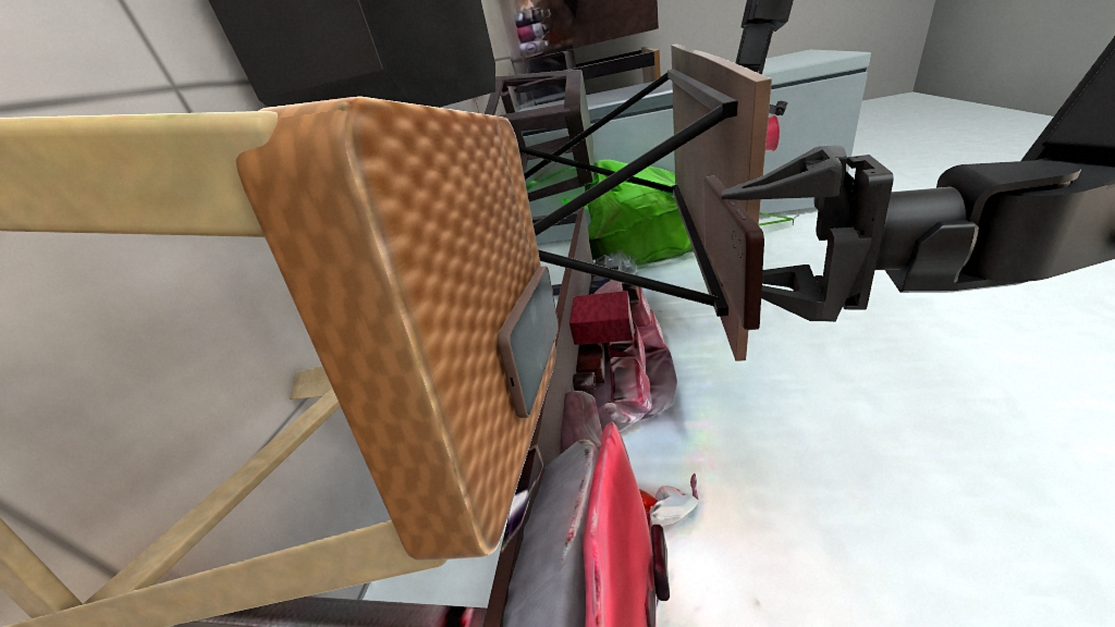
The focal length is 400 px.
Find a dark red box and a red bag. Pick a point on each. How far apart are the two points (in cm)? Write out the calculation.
Dark red box: pixel (592, 311), depth: about 91.8 cm
Red bag: pixel (575, 581), depth: about 40.9 cm
Difference across the image: about 28.3 cm
Depth difference = 91.8 - 40.9 = 50.9 cm
Total distance = sqrt(difference across the image^2 + depth difference^2) = sqrt(28.3^2 + 50.9^2) = 58.2 cm
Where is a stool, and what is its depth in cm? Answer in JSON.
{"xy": [343, 212], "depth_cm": 16.6}
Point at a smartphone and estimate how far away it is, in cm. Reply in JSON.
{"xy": [529, 335], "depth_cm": 34.8}
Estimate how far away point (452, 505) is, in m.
0.23
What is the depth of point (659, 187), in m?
1.17
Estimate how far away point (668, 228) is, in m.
1.56
